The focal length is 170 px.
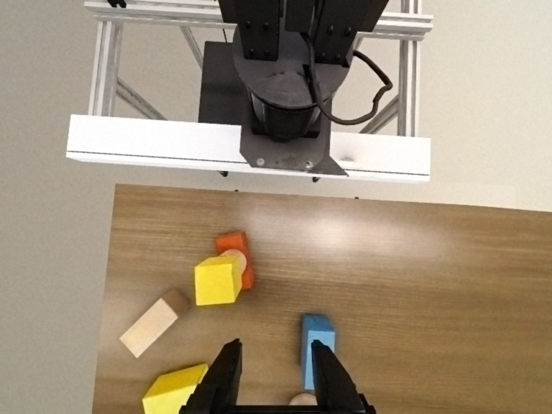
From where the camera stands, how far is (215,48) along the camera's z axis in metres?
0.492

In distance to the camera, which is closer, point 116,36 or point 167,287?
point 167,287

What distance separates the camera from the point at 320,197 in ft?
0.737

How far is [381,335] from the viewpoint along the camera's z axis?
0.217 metres

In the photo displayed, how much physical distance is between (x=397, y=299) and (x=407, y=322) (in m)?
0.030

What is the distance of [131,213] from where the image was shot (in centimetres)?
22.3

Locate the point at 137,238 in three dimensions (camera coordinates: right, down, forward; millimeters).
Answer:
(-175, 41, 221)

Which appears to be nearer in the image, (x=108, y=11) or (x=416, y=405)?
(x=416, y=405)

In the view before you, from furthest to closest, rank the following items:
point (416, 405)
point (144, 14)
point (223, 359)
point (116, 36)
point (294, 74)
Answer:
point (116, 36)
point (144, 14)
point (416, 405)
point (294, 74)
point (223, 359)

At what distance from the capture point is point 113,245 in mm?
221

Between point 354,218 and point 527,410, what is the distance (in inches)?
12.32

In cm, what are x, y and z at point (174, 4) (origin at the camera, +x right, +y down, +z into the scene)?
(-14.8, -29.5, 25.4)

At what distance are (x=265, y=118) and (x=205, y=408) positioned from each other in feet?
0.704

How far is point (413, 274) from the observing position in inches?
8.67

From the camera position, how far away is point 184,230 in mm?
222

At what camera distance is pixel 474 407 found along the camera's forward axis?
0.213 metres

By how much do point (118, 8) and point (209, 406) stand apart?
45.8 cm
